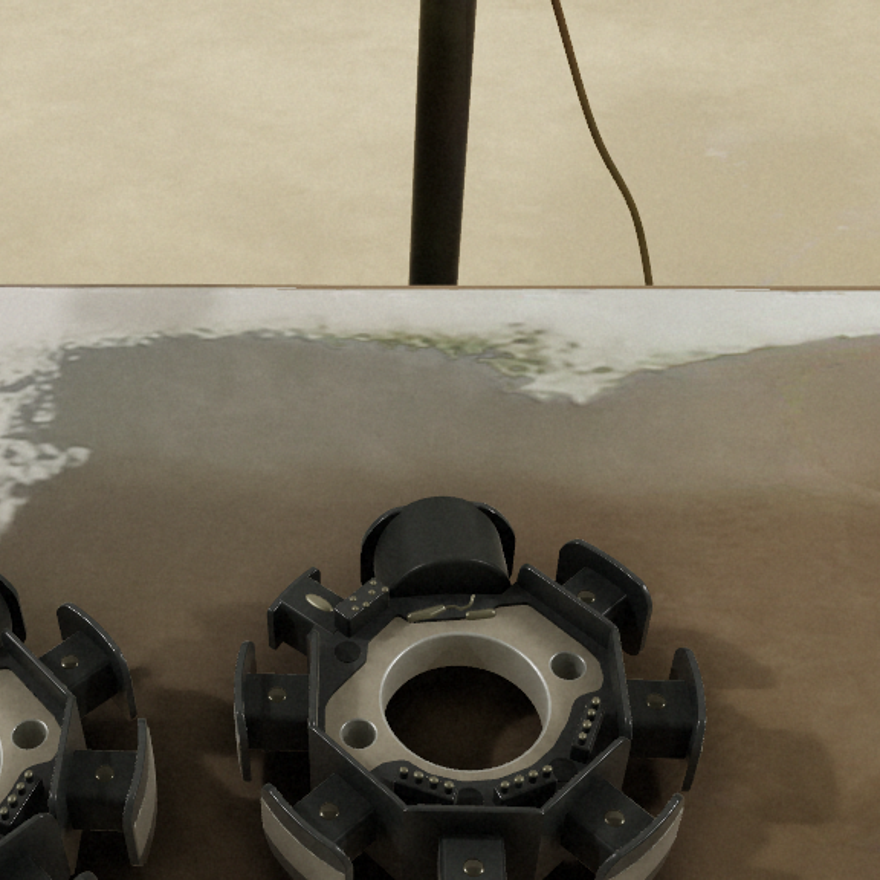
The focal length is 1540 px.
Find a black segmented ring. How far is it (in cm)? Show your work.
Location: (437, 572)
Opposite edges: (233, 688), (703, 688)
Apparent size = 703 - 233 = 470 px
Actual size ~ 8.5 cm
Distance from the camera = focal length * actual size / apparent size = 1540 * 8.5 / 470 = 27.9 cm
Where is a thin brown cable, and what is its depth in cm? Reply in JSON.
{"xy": [581, 92], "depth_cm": 107.5}
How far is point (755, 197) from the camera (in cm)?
188.5
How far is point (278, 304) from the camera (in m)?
0.406
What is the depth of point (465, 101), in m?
1.124
